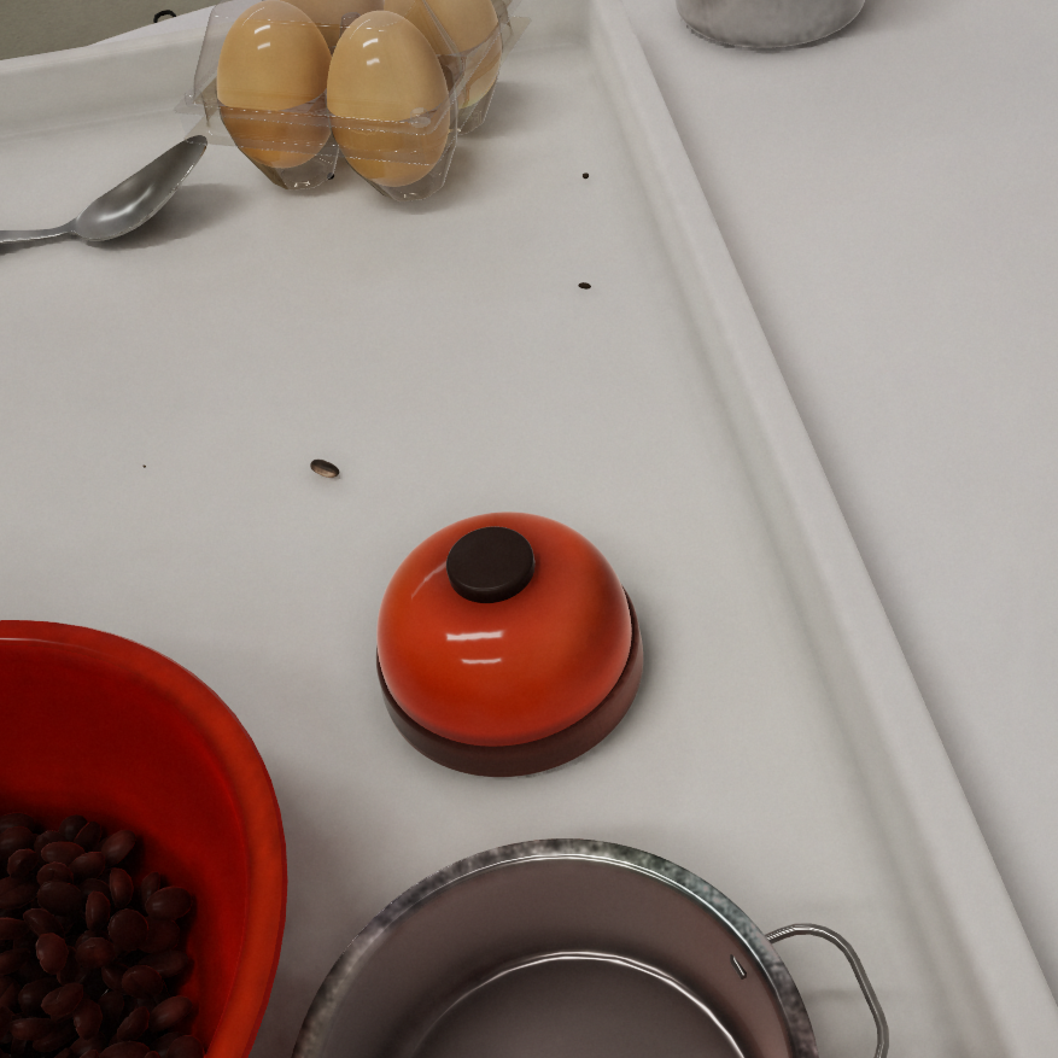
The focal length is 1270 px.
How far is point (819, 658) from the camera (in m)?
0.329
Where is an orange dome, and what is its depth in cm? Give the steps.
Pixel: (529, 670)
Edges: (376, 644), (641, 644)
Apparent size = 641 - 376 = 265 px
True size ≈ 6.8 cm
Depth = focal length * true size / apparent size = 1270 * 6.8 / 265 = 32.6 cm
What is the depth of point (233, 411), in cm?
42.1
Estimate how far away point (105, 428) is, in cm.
42.1
